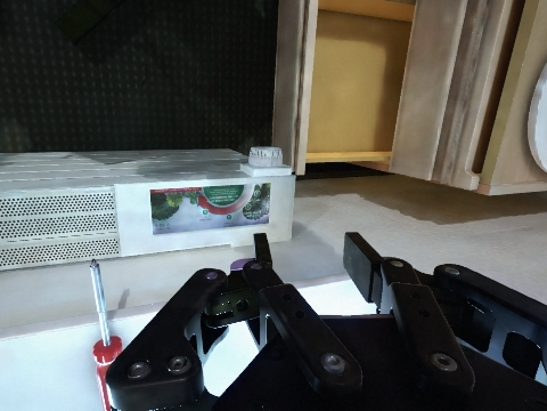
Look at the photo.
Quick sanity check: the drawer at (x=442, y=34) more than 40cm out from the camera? Yes.
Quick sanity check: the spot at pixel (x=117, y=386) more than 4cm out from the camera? Yes.
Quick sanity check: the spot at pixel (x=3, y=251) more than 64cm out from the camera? No.
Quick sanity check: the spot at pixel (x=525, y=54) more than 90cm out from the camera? No.
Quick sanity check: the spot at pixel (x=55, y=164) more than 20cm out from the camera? Yes.
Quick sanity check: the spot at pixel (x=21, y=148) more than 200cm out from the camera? No.
